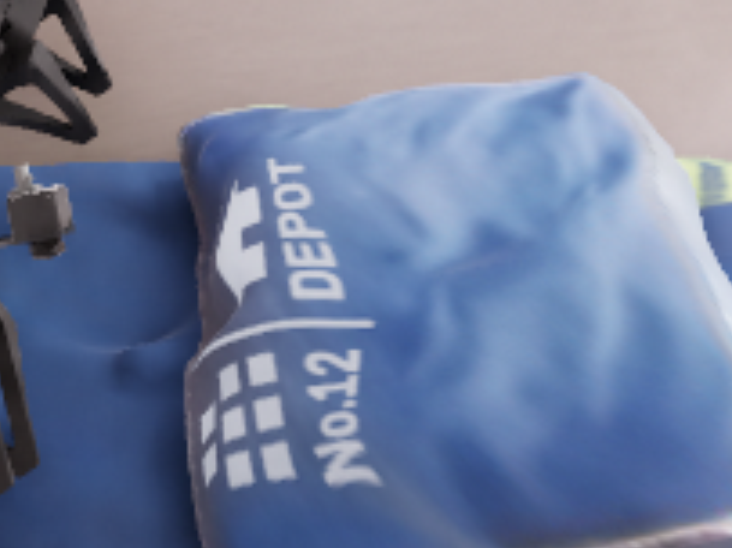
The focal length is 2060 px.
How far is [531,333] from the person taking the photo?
1.05 m

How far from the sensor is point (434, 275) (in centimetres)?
108.2

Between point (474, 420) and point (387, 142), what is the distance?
0.698 ft

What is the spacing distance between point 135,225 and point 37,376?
0.13 metres

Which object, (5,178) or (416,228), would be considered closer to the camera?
(416,228)

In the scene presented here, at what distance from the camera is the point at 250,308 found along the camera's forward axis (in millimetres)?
1071

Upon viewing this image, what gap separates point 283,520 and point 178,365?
0.493ft

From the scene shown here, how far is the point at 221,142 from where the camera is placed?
1179 millimetres

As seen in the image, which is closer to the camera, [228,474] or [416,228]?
[228,474]

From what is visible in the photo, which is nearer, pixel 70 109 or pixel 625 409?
pixel 625 409

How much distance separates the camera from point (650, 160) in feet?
3.74

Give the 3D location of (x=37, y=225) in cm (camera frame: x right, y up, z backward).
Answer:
(-15.9, 2.4, -99.0)

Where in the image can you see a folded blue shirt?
[470, 326]

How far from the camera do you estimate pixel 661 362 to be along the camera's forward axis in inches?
41.32

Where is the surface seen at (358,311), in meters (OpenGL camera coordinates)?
(-0.004, -0.019, -1.062)

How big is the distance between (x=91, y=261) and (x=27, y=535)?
20.3 centimetres

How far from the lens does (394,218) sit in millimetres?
1119

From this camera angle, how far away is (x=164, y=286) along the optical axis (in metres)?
1.17
